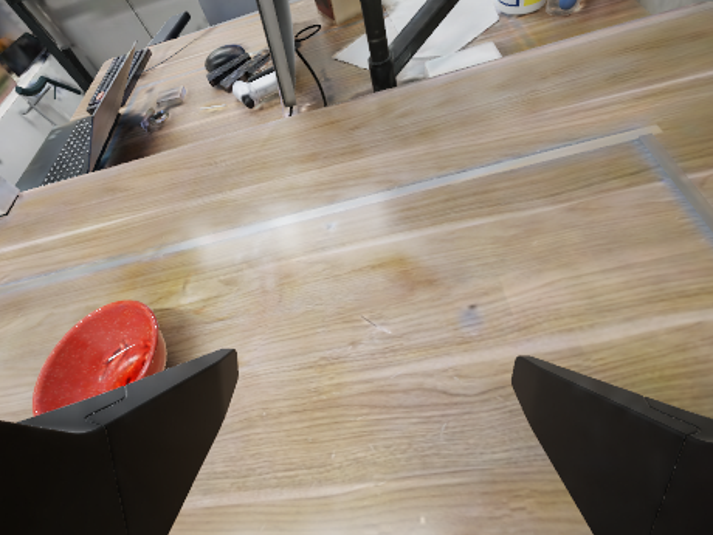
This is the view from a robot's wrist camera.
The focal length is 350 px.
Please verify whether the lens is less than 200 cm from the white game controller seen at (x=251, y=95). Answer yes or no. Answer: Yes.
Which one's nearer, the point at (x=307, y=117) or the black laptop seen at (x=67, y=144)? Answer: The point at (x=307, y=117).
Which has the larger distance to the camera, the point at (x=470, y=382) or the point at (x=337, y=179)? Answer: The point at (x=337, y=179).
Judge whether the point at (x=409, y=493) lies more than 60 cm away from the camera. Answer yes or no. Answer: No.
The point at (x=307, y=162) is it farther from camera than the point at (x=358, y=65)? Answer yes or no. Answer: No.
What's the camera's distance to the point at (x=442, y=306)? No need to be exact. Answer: 40 cm.
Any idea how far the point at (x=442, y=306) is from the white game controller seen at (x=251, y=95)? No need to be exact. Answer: 71 cm.
